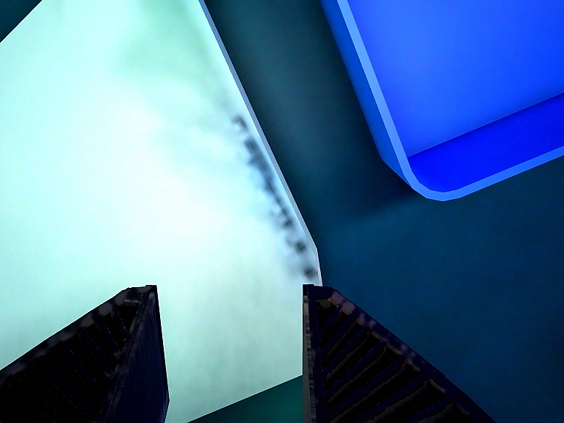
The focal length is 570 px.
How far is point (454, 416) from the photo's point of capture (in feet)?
0.233

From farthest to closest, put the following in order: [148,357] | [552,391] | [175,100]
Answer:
1. [552,391]
2. [175,100]
3. [148,357]

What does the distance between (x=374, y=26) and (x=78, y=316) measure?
145mm

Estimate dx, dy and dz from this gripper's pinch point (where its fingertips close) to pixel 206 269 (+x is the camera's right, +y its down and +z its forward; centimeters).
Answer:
(-1.7, -0.3, 9.1)

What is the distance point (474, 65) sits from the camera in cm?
20.9

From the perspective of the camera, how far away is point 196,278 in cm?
18.9

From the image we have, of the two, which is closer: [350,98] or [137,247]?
[137,247]

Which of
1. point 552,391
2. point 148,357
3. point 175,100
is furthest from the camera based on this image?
point 552,391

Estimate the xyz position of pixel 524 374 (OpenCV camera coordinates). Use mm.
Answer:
(102, 68, 237)

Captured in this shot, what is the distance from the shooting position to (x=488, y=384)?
238 millimetres

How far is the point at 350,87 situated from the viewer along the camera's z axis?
21.8 cm

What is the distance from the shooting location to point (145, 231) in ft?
0.612

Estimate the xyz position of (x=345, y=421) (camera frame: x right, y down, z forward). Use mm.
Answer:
(8, 26, 71)

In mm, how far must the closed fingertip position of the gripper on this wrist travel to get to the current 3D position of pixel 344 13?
97

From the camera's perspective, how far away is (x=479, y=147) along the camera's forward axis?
0.190 meters

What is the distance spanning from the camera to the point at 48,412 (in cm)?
6.9

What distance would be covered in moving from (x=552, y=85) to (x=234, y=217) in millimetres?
128

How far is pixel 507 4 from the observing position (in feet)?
0.676

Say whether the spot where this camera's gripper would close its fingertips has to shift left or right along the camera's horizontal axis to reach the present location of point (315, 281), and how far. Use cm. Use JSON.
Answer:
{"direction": "right", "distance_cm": 2.0}

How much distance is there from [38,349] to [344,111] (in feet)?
0.533

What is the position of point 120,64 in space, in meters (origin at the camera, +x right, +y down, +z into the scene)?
(-0.051, -0.046, 0.178)

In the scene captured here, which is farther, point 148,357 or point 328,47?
point 328,47

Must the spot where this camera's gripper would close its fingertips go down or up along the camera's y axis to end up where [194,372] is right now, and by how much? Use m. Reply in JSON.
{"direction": "down", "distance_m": 0.033}

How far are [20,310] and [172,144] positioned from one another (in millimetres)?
76

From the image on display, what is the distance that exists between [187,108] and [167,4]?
0.032 m

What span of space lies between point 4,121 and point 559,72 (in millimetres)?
195
